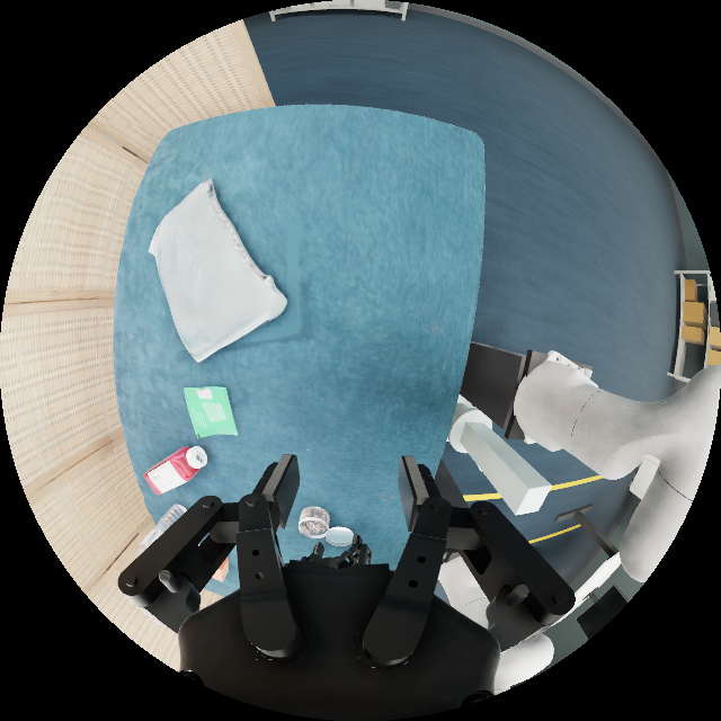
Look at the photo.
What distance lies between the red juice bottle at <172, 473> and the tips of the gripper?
About 44.7 centimeters.
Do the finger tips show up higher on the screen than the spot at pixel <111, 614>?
Yes.
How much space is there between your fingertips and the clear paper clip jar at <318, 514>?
Approximately 36.8 centimeters.
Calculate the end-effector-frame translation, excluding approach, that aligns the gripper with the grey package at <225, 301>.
19.7 centimeters left and 10.9 centimeters up.
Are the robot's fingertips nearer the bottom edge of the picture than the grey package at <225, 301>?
Yes.
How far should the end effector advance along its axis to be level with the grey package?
23.1 centimeters from the fingertips.
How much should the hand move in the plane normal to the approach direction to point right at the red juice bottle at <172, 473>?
It's 35.4 centimeters left and 19.6 centimeters down.
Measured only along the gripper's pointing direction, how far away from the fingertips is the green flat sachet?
Looks like 24.6 centimeters.
